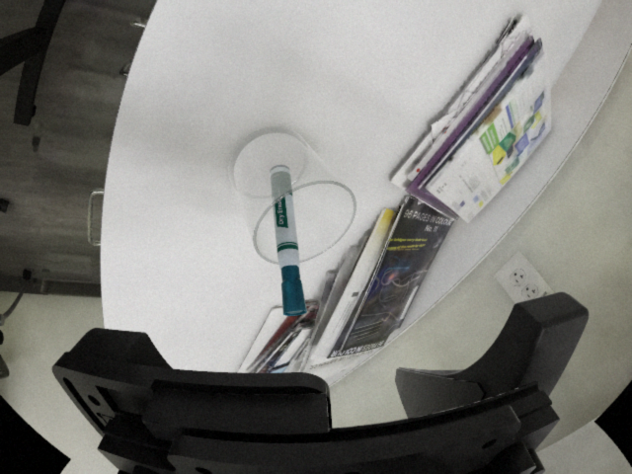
Input: The thin book at (x=493, y=137) — depth? Round it.
Output: 30 cm
Input: Looking at this photo, would you say the clear glass cup at (x=328, y=203) is nearer to the camera than the surface at (x=114, y=140)? (yes/no)
Output: no
Input: The dark magazine at (x=407, y=251) is how far from the camera? Round it.
Output: 46 cm
Input: What is the Euclidean distance between the surface at (x=344, y=104) and the dark magazine at (x=407, y=251)? Round it.
Output: 29 cm
Input: How far from the thin book at (x=493, y=137) is the surface at (x=14, y=142)? Round it.
Output: 142 cm
Input: Which sits closer to the camera, the surface at (x=499, y=378) or the surface at (x=404, y=85), in this frame?
Output: the surface at (x=499, y=378)
Input: Find the distance between the surface at (x=392, y=424) and the camera. Round it.
Output: 4 cm
Input: Compare the depth of the surface at (x=344, y=104) and the surface at (x=372, y=224); which is closer to the camera?
Output: the surface at (x=344, y=104)
